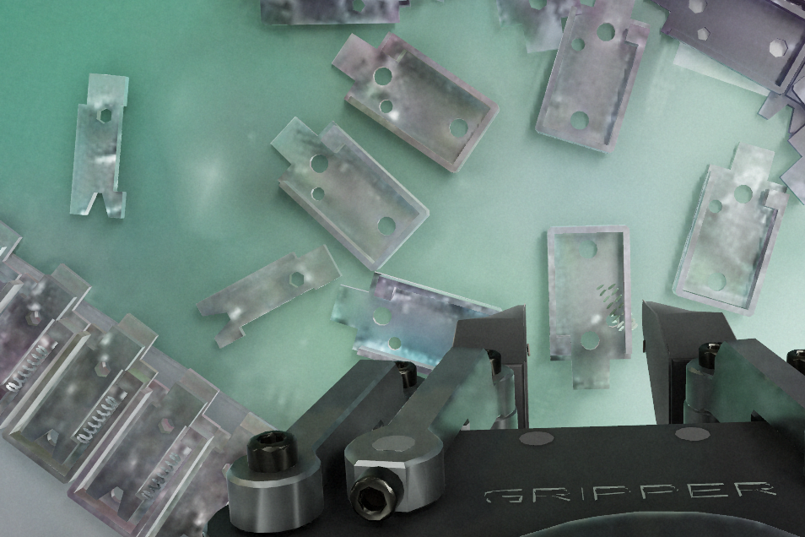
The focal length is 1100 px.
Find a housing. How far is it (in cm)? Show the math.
Position in the image: (576, 80)
Edge pixels: (557, 52), (636, 75)
Apparent size = √((636 − 557)² + (75 − 52)²) = 82 px
True size ≈ 1.8 cm
Depth = focal length × true size / apparent size = 1100 × 1.8 / 82 = 24.1 cm
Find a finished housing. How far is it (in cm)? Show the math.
Position in the image: (137, 444)
Edge pixels: (99, 519), (203, 377)
Apparent size = √((203 − 99)² + (519 − 377)²) = 176 px
True size ≈ 3.8 cm
Depth = focal length × true size / apparent size = 1100 × 3.8 / 176 = 23.8 cm
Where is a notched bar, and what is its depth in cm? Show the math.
Position in the image: (89, 174)
Edge pixels: (98, 193), (108, 75)
Apparent size = √((108 − 98)² + (193 − 75)²) = 118 px
True size ≈ 2.7 cm
Depth = focal length × true size / apparent size = 1100 × 2.7 / 118 = 25.2 cm
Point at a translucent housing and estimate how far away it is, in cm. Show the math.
Position in the image: (580, 295)
Edge pixels: (588, 225), (592, 389)
Apparent size = √((592 − 588)² + (389 − 225)²) = 164 px
True size ≈ 3.8 cm
Depth = focal length × true size / apparent size = 1100 × 3.8 / 164 = 25.5 cm
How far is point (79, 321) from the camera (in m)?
0.25
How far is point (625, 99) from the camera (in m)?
0.25
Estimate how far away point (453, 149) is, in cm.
25.2
